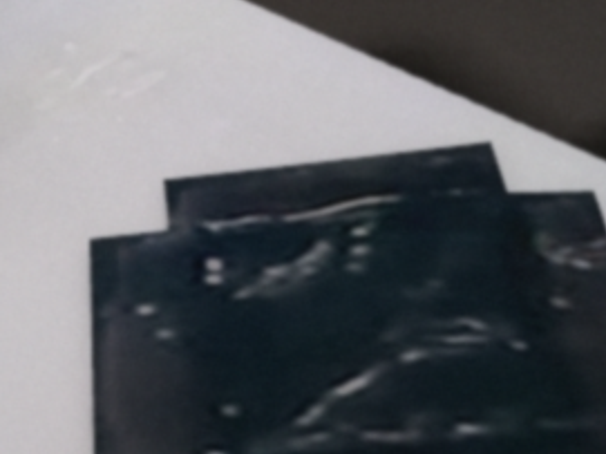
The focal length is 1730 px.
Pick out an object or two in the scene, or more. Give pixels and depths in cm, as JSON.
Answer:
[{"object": "dark flat sheet", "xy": [247, 316], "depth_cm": 48.9}]

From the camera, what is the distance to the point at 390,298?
492mm

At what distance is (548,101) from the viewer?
5.483 ft

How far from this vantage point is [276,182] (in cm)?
53.4

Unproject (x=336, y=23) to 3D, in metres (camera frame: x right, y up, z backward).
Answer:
(0.034, 0.209, -1.793)

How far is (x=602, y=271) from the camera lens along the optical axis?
496 mm

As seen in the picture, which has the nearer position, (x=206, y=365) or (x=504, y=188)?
(x=206, y=365)

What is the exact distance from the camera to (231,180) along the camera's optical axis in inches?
21.11

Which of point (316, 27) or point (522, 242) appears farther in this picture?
point (316, 27)

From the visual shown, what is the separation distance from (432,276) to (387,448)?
6.7 cm

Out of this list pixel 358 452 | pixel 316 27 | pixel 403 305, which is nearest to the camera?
pixel 358 452

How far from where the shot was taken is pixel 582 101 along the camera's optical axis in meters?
1.668

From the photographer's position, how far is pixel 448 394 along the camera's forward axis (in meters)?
0.462

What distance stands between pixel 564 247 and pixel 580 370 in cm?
5.0

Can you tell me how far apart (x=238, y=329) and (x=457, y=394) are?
0.065 metres

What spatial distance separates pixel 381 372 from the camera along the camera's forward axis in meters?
0.470

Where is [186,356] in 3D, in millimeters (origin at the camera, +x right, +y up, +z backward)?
(-32, -36, -478)

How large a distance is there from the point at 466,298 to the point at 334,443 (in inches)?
2.58
